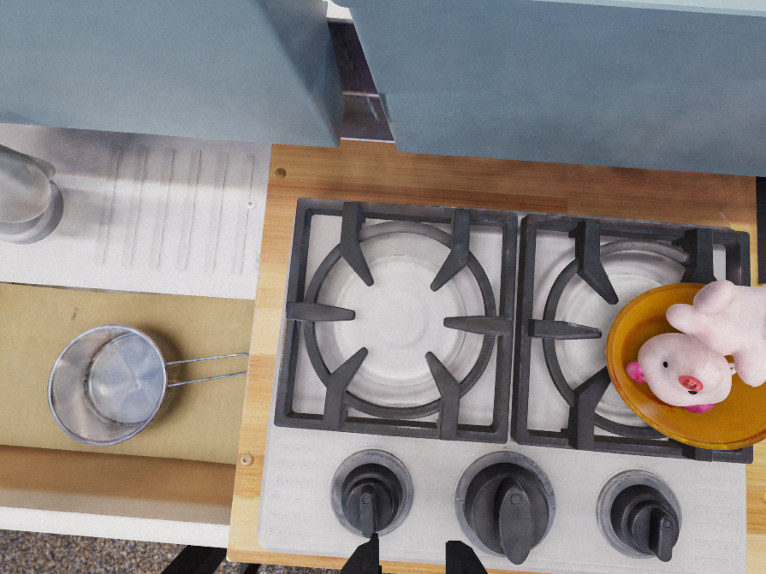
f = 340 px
To be level with the pink stuffed pig at column 714, row 320, the gripper must still advance 1.7 centimeters.
Distance from the claw tips to the stove knob at column 369, row 510 is estimated at 5.2 centimeters.
The left/right displacement of the pink stuffed pig at column 714, row 320 relative to the tool tip is 13.8 centimeters to the right.
The end effector points straight at the silver metal pan at column 141, row 369 after shifting 24.5 centimeters to the left and 4.1 centimeters up.
In the wrist camera view, aligning the jaws with the point at column 141, row 308 takes a move of 25.3 centimeters to the left and 9.6 centimeters up.
The forward offset of the silver metal pan at column 141, row 369 from the gripper's fingertips along the approach axis is 17.3 centimeters.
Seen from the wrist camera, the point at column 75, row 443 is offset from the fingertips by 29.9 centimeters to the left.
